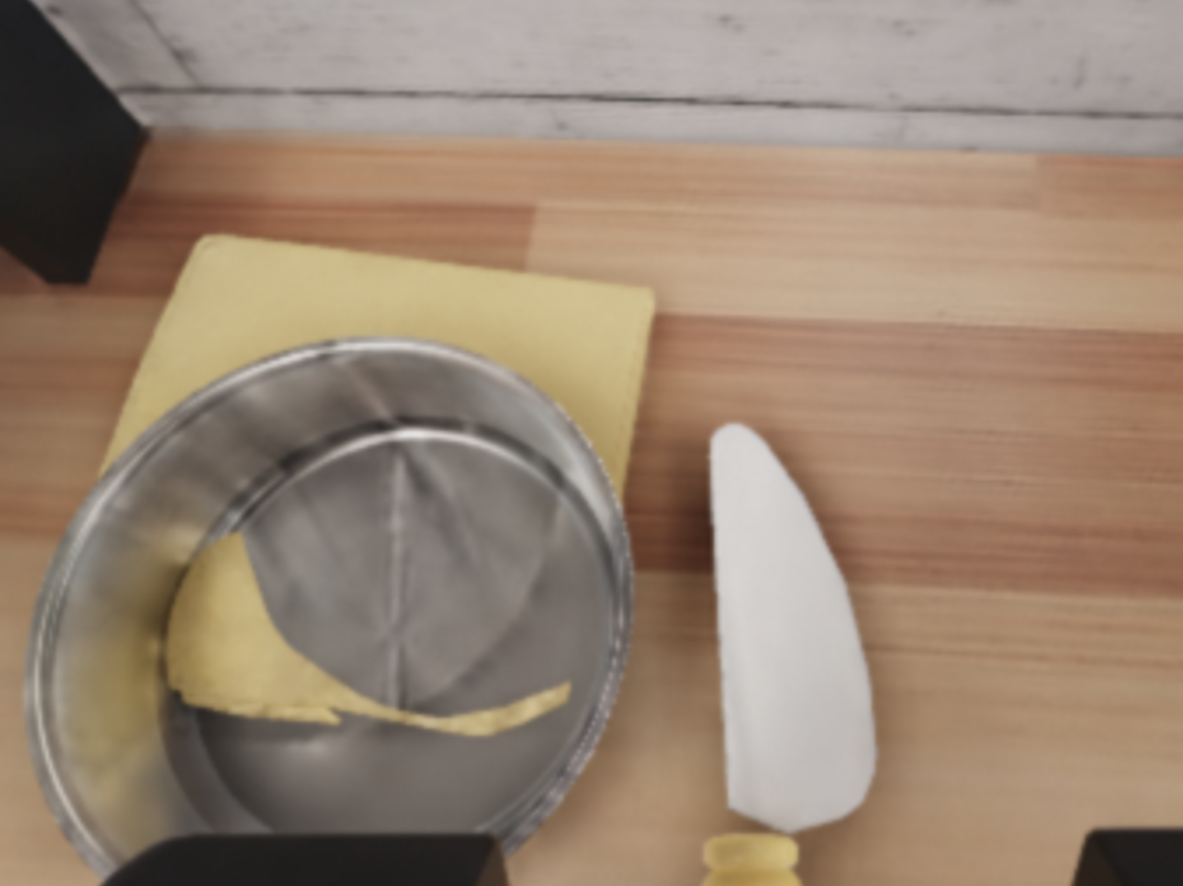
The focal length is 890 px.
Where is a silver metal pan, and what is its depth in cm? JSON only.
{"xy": [418, 530], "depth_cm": 18.1}
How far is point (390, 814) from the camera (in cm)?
16.2
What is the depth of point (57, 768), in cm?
14.0
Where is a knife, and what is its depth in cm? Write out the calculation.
Location: (796, 632)
Endpoints: (785, 473), (804, 829)
Apparent size = √((804 − 785)² + (829 − 473)²) = 357 px
Real size ≈ 6.4 cm
Depth = focal length × real size / apparent size = 890 × 6.4 / 357 = 16.0 cm
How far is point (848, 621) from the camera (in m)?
0.162
